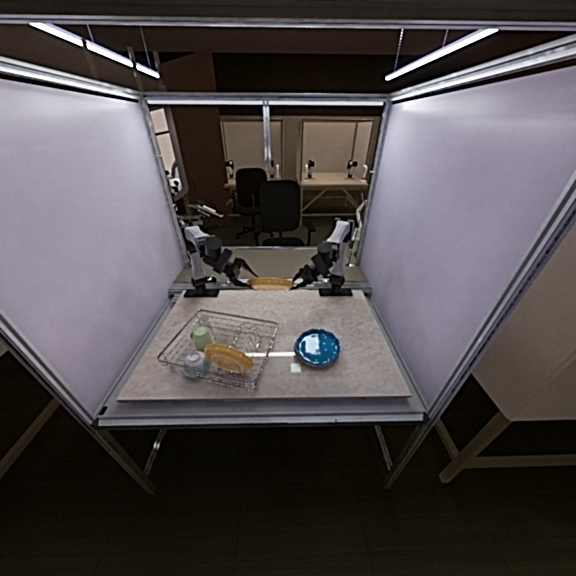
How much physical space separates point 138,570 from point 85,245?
1.39 meters

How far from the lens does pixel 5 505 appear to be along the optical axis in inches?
47.02

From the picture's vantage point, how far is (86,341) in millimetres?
854

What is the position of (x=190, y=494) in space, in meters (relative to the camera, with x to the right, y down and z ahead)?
(-0.508, 1.081, 1.234)

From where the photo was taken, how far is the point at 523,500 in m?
1.22

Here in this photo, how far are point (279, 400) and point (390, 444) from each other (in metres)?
0.97

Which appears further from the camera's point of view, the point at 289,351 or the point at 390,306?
the point at 390,306

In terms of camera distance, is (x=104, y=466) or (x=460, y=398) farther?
(x=460, y=398)

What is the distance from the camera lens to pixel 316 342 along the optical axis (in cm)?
106.6

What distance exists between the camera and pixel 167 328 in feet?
3.87

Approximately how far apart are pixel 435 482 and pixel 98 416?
5.435 ft

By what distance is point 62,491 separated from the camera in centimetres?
124.1

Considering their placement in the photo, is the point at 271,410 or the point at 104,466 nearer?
the point at 271,410

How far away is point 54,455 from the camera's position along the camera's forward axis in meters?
1.38

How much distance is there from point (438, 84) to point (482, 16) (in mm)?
680

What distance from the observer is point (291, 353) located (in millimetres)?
1049

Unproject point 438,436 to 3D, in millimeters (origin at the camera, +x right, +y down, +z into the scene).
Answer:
(939, 928, 1472)
